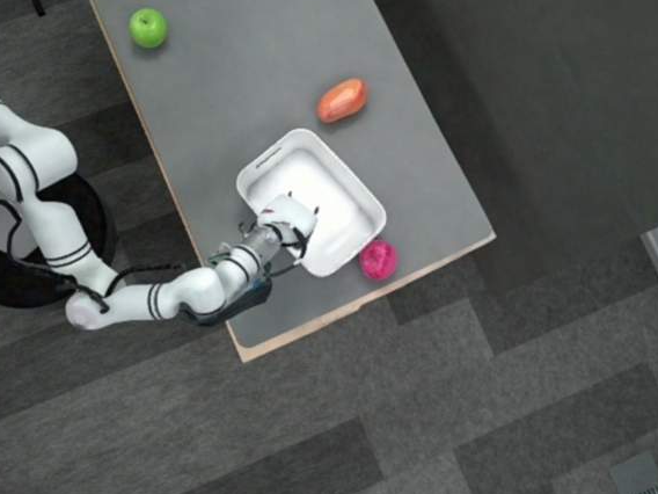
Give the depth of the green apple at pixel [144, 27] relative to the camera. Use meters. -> ~1.48m
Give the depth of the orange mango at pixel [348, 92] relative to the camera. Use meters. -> ~1.49m
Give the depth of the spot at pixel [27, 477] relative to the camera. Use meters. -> ~2.10m
